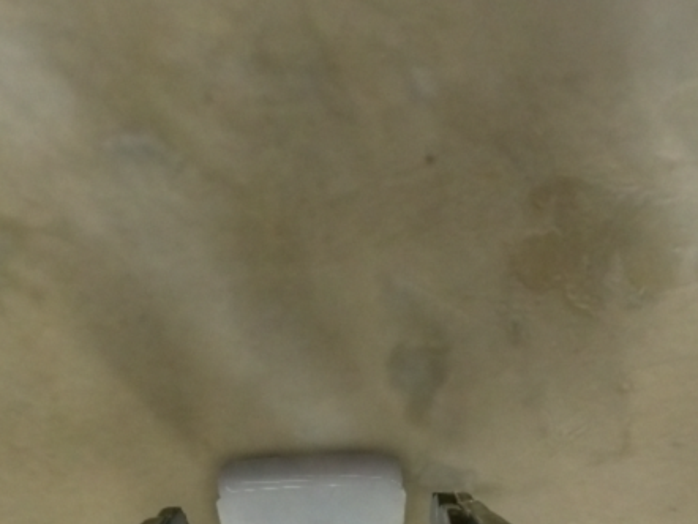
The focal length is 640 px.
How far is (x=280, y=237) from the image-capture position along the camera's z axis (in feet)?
0.431

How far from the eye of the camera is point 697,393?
155mm

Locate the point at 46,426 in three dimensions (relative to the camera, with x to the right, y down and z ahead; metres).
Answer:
(-0.072, 0.040, 0.147)

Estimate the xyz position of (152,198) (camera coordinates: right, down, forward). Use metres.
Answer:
(-0.038, -0.011, 0.127)

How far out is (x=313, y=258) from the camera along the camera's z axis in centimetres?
13.4

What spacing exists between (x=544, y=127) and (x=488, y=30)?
0.020 m

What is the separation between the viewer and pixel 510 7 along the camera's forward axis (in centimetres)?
11.8

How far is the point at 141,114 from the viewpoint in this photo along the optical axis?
12.1 cm

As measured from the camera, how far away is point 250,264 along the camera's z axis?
133 millimetres

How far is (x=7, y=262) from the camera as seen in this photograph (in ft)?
0.426

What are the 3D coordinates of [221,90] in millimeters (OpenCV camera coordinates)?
(-22, -28, 120)

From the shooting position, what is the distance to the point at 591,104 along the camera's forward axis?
0.410ft

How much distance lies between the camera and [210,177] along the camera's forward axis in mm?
126
